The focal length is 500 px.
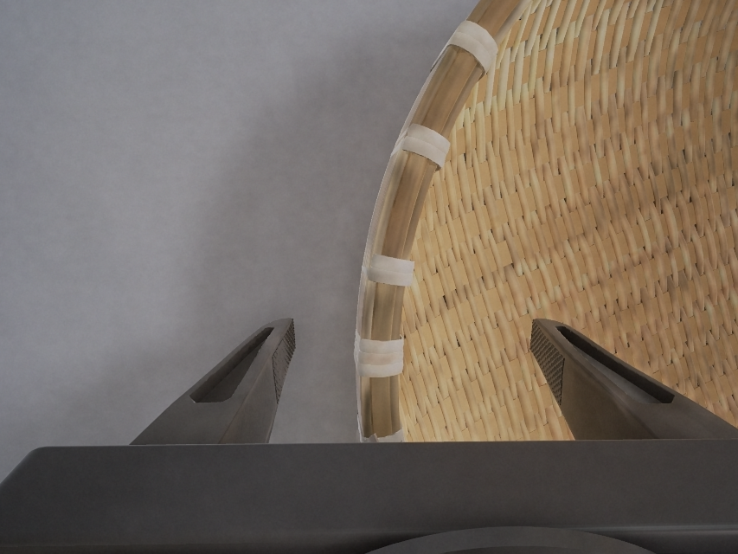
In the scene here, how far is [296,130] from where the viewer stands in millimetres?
184

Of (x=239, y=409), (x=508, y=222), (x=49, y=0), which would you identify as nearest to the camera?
(x=239, y=409)

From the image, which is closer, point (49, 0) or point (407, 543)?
point (407, 543)

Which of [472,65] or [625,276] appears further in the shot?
[625,276]

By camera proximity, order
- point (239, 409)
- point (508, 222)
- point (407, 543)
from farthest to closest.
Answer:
point (508, 222)
point (239, 409)
point (407, 543)

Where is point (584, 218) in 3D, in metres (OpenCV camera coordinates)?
(0.090, -0.024, 0.209)

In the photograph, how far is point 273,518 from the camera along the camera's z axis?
0.053 meters

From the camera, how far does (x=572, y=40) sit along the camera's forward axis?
7.05 inches

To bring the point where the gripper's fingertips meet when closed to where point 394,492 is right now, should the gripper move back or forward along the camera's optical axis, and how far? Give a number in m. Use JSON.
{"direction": "back", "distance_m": 0.090}

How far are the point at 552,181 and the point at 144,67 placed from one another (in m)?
0.157

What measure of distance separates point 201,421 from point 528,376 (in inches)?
6.17

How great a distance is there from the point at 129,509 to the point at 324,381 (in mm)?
143

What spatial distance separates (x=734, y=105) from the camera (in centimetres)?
21.1

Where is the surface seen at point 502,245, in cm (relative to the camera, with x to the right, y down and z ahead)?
(5.4, -1.3, 20.2)

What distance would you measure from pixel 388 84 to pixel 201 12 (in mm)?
69

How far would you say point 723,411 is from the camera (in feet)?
0.763

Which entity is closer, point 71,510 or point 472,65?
point 71,510

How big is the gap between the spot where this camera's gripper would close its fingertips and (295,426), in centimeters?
7.6

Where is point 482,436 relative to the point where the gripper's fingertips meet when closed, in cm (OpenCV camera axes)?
(3.3, 4.8, 5.9)

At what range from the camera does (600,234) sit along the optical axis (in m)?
0.212

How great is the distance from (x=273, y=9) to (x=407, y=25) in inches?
1.94

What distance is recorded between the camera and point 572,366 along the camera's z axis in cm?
11.6

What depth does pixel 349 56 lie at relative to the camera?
0.186m

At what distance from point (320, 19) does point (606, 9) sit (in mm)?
101

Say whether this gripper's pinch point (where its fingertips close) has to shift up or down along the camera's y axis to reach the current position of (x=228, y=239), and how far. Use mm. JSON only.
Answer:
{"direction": "up", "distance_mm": 30}

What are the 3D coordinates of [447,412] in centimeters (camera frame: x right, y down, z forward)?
(3.1, 5.3, 19.6)

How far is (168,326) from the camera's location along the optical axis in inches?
7.11
